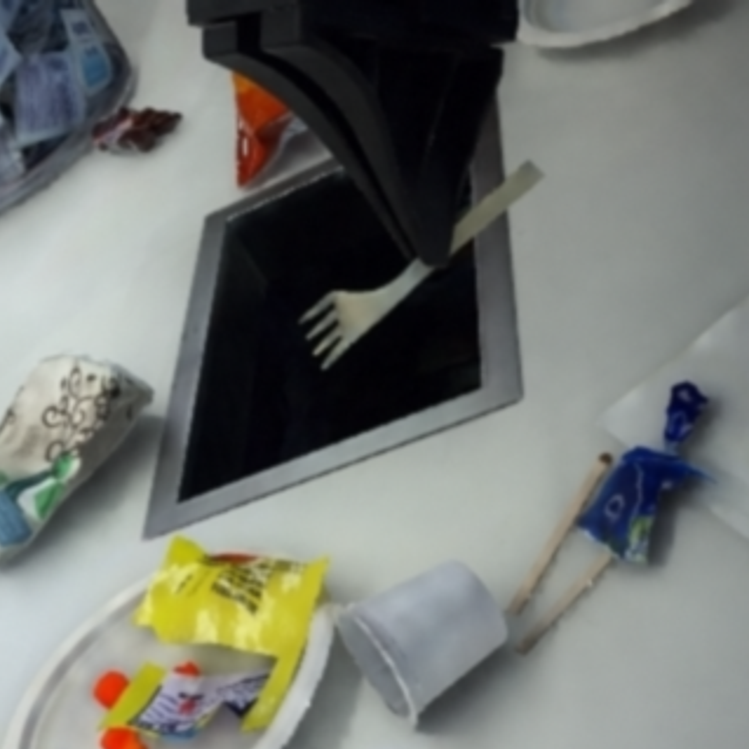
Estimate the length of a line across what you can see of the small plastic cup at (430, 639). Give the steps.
Real size ≈ 3.9 cm
Endpoints: (391, 587), (459, 678)
Size in the image = √((459 − 391)² + (678 − 587)²) = 114 px
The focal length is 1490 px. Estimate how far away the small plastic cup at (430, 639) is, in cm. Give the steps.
Depth = focal length × real size ÷ size in the image = 1490 × 3.9 ÷ 114 = 51.0 cm
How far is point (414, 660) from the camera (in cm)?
49.6
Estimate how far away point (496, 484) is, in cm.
58.8
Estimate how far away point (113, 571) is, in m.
0.68
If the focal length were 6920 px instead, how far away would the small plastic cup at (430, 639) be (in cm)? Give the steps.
Depth = focal length × real size ÷ size in the image = 6920 × 3.9 ÷ 114 = 236.7 cm
